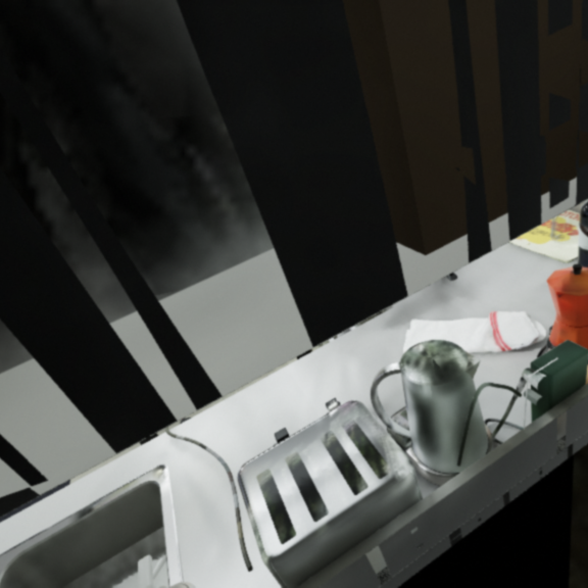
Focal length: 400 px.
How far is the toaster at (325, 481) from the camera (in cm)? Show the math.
Real size ~ 26.5 cm
Edges: (253, 532), (390, 436)
Size in the image = sqrt((390 - 253)**2 + (532 - 436)**2) = 167 px
Depth = focal length * real size / size in the image = 400 * 26.5 / 167 = 63.5 cm
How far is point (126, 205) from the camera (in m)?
0.585
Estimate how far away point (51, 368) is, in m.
0.328
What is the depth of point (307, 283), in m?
0.401
